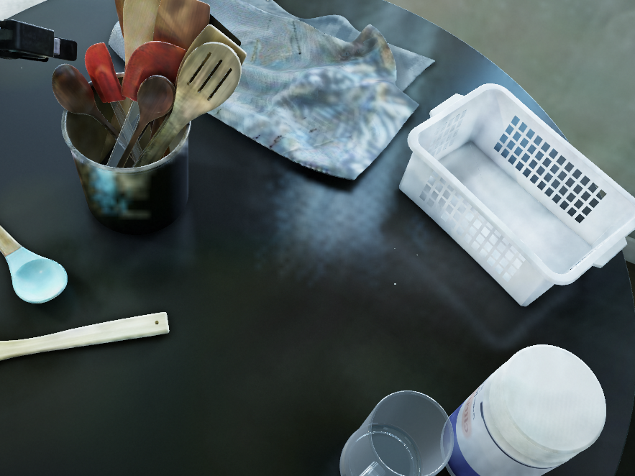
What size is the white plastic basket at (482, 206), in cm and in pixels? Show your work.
Actual size ≈ 29.0 cm
Edge pixels: (431, 110), (592, 265)
Size in the image = √((592 − 431)² + (265 − 110)²) = 223 px
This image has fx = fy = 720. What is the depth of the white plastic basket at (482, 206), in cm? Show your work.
Distance = focal length × actual size / size in the image = 720 × 29.0 / 223 = 93.6 cm
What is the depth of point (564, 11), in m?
1.47
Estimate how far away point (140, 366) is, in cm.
84.6
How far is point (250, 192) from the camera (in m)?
1.00
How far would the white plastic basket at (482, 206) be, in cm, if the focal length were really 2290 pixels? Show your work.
Distance = focal length × actual size / size in the image = 2290 × 29.0 / 223 = 297.8 cm
